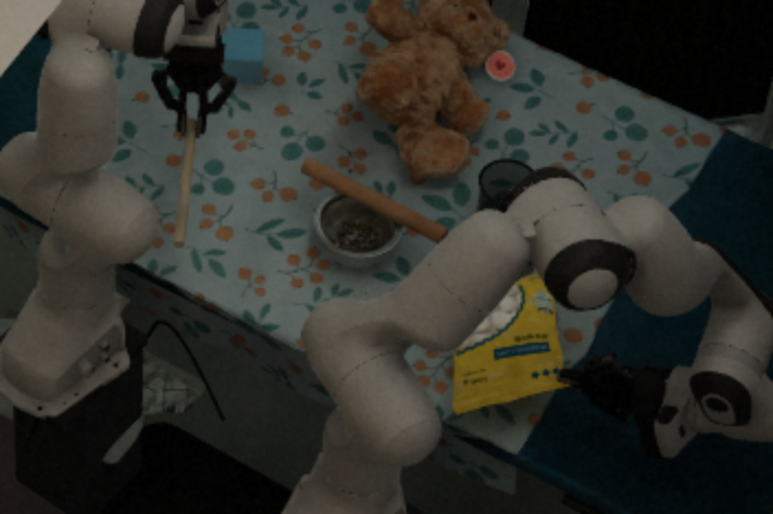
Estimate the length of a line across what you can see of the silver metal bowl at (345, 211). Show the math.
Real size ≈ 12.8 cm
Edge pixels: (314, 214), (389, 252)
Size in the image = √((389 − 314)² + (252 − 214)²) = 84 px
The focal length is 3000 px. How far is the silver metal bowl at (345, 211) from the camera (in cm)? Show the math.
Distance = focal length × real size ÷ size in the image = 3000 × 12.8 ÷ 84 = 457.1 cm
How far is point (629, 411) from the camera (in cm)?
429.9
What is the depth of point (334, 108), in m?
4.743
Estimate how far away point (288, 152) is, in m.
4.684
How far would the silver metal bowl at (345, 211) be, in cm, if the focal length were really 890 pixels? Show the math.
Distance = focal length × real size ÷ size in the image = 890 × 12.8 ÷ 84 = 135.6 cm
